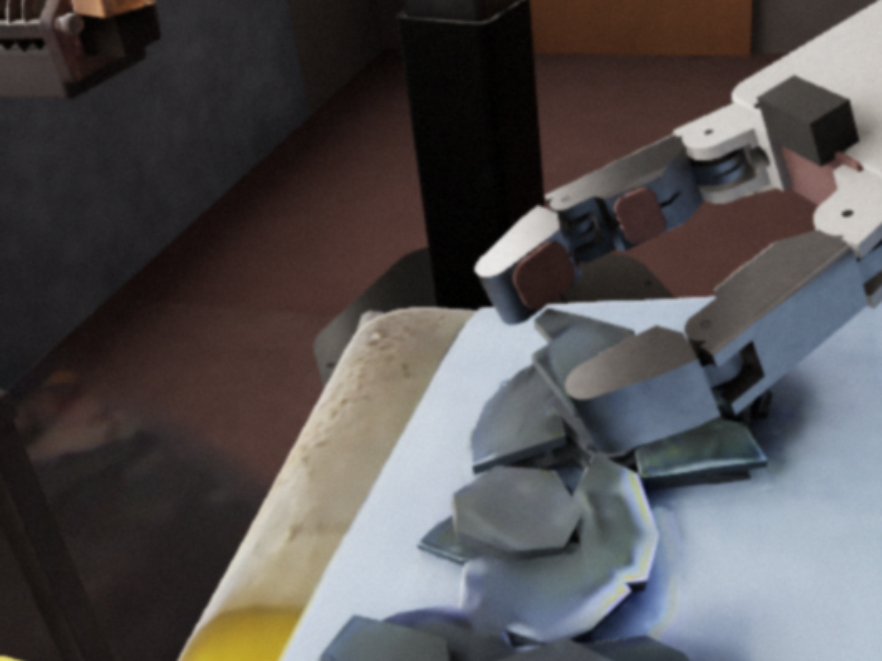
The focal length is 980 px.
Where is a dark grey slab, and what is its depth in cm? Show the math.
Pixel: (543, 528)
Endpoints: (452, 520), (576, 504)
Apparent size = sqrt((576 - 452)**2 + (520 - 504)**2) = 125 px
Actual size ~ 5.3 cm
Distance from the camera = focal length * actual size / apparent size = 980 * 5.3 / 125 = 41.6 cm
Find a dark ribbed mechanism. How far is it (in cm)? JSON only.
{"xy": [27, 2], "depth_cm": 69.5}
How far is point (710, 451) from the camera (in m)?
0.423
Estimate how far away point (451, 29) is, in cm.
127.9
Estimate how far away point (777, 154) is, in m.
0.488
